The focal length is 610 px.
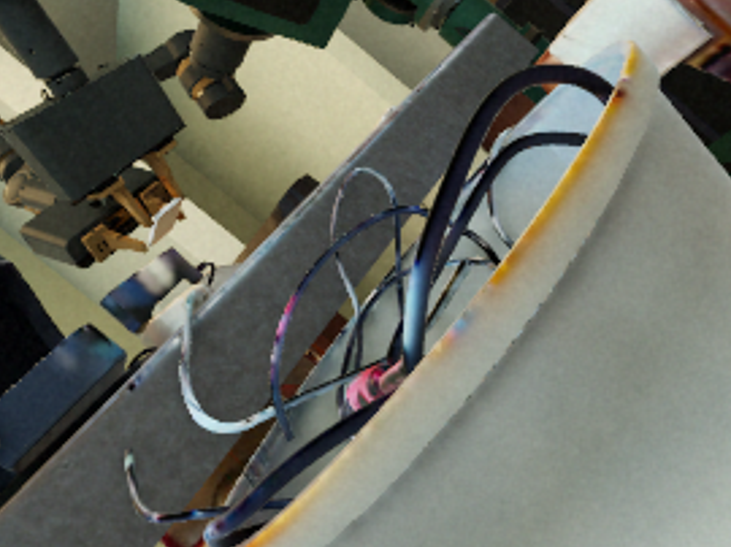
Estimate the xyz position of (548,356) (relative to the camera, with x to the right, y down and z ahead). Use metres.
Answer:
(0.050, 0.020, 0.164)

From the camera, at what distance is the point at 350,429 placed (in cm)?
20.9

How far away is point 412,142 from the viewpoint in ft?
1.805

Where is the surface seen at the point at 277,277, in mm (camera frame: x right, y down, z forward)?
(-57, -4, 467)

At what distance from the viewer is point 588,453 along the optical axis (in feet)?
0.561

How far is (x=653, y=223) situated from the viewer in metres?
0.173

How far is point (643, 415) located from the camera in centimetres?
17.1

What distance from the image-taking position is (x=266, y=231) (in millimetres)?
991

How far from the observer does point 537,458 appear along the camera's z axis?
17.1cm

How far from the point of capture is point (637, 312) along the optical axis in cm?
16.8

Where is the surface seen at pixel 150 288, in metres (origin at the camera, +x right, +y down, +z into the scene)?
(-0.178, 0.002, 0.586)

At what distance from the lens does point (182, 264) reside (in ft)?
1.975
